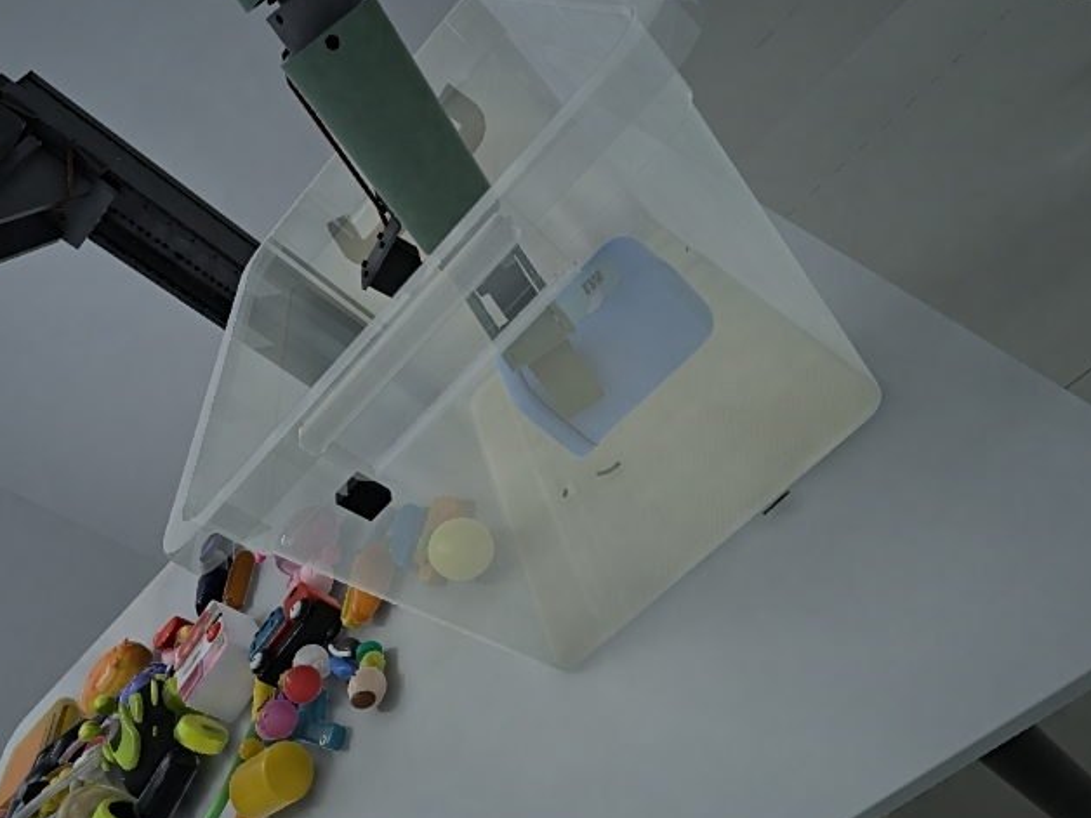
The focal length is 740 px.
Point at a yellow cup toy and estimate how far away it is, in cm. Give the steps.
Location: (256, 780)
Edges: (229, 784), (307, 791)
Apparent size = √((307 - 229)² + (791 - 784)²) = 78 px
True size ≈ 5.9 cm
Distance from the camera = focal length × true size / apparent size = 740 × 5.9 / 78 = 56.0 cm
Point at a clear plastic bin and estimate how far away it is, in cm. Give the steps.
Location: (555, 419)
Edges: (257, 552), (727, 154)
Apparent size = √((727 - 257)² + (552 - 154)²) = 616 px
True size ≈ 24.4 cm
Distance from the camera = focal length × true size / apparent size = 740 × 24.4 / 616 = 29.3 cm
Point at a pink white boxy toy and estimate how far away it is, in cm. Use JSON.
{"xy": [223, 676], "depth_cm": 67.5}
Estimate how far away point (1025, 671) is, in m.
0.263
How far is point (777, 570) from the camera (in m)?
0.359
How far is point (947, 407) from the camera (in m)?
0.341
